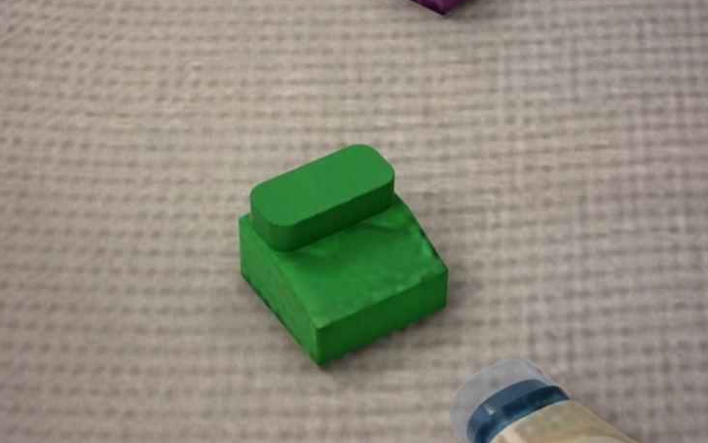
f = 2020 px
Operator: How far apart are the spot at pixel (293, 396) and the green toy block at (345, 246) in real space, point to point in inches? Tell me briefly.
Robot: Roughly 2.6 inches in a straight line.
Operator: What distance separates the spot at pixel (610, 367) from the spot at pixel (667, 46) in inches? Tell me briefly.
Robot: roughly 8.6 inches
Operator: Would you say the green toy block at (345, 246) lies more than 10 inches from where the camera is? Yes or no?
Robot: yes
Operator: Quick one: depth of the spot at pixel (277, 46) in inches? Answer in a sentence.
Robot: The spot at pixel (277, 46) sits about 39.1 inches away.
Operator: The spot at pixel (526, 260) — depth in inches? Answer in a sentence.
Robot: It's roughly 34.9 inches from the lens.
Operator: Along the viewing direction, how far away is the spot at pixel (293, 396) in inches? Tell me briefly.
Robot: Around 32.6 inches.
